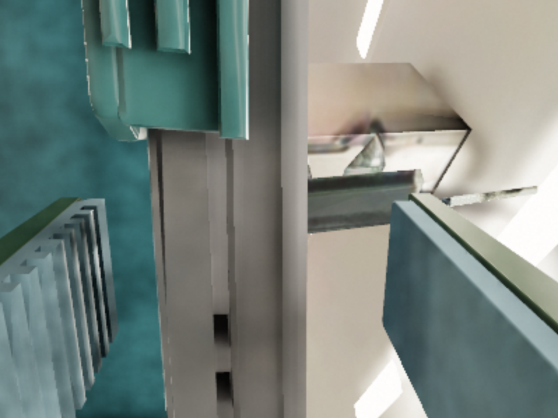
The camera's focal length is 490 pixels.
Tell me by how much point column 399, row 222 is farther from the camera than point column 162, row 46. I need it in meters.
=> 0.040 m
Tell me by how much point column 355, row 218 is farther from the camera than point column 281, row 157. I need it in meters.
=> 1.933 m
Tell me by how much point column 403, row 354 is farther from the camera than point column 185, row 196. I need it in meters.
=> 0.027 m
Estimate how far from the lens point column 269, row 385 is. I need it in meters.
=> 0.054 m
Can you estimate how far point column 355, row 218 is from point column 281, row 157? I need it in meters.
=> 1.958 m
